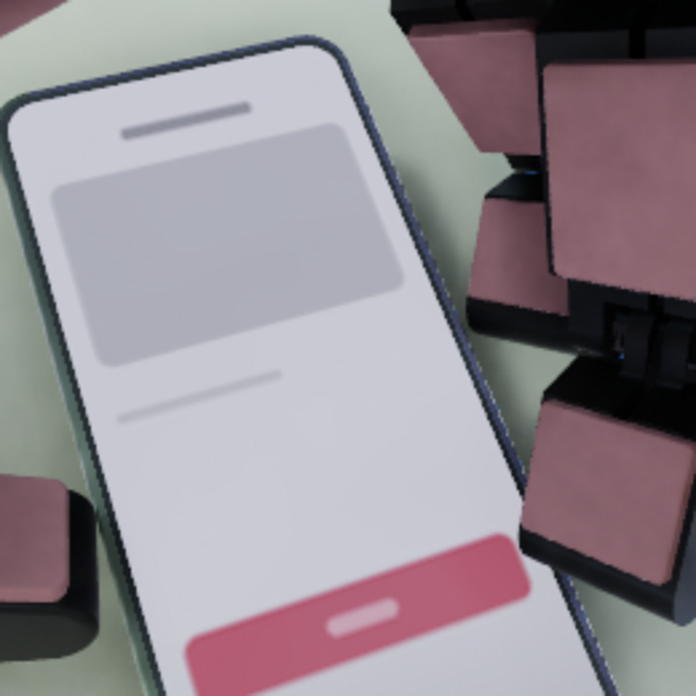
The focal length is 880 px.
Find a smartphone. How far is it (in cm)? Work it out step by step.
Position in the image: (293, 563)
Edge pixels: (99, 532), (502, 420)
Span in pixels = sqrt((502 - 99)^2 + (532 - 420)^2) = 418 px
True span: about 7.6 cm
Distance from the camera = focal length * true span / span in pixels = 880 * 7.6 / 418 = 16.0 cm
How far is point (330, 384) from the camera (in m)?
0.165
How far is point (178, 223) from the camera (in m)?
0.172
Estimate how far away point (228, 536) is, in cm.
15.3
